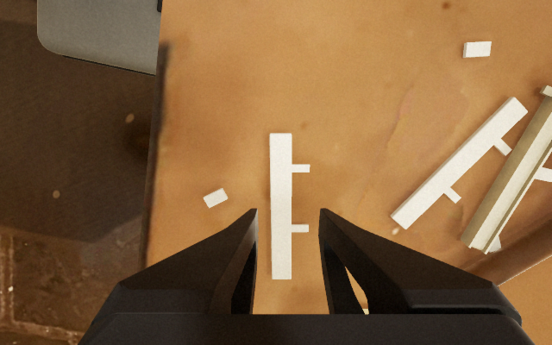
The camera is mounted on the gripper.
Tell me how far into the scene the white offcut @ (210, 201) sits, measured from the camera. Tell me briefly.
Approximately 0.165 m.

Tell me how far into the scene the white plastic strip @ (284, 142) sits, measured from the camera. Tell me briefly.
Approximately 0.156 m.

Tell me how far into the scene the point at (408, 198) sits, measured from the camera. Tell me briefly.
Approximately 0.166 m.

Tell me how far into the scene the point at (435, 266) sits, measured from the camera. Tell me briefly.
Approximately 0.063 m.

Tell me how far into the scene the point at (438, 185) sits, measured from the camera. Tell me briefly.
Approximately 0.162 m.

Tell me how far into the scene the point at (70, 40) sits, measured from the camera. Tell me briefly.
Approximately 0.699 m.

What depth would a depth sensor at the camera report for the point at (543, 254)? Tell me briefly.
Looks like 0.160 m.

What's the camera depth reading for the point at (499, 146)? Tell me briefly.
Maybe 0.158 m.

